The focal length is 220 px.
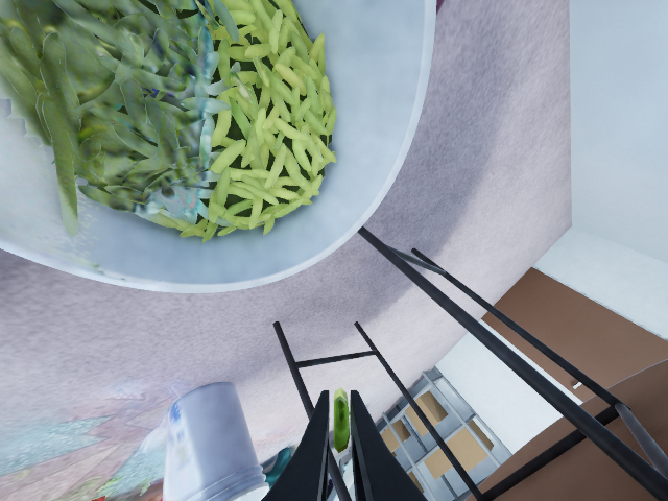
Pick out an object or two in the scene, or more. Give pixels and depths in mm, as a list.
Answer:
- green edamame pod (340, 445): 92 mm

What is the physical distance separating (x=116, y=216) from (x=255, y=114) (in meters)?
0.15

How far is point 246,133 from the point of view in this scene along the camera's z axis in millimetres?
222

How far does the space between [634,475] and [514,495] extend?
58.2cm

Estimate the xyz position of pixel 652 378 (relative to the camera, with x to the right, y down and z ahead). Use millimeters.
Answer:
(872, 350, 599)

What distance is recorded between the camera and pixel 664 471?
0.31m

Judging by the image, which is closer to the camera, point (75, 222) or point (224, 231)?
point (75, 222)

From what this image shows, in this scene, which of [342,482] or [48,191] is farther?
[342,482]

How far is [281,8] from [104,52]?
0.18 m

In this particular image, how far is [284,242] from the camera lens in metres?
0.25

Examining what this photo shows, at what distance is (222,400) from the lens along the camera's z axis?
0.84 metres

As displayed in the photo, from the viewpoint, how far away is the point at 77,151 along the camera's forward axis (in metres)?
0.17

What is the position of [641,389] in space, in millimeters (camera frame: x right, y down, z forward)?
(833, 377, 593)

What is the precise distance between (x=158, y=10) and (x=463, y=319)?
559mm

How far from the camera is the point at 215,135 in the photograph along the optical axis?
203 millimetres

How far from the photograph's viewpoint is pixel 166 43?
181 mm

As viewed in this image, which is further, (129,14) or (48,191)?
(129,14)

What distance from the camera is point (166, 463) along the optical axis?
2.326ft
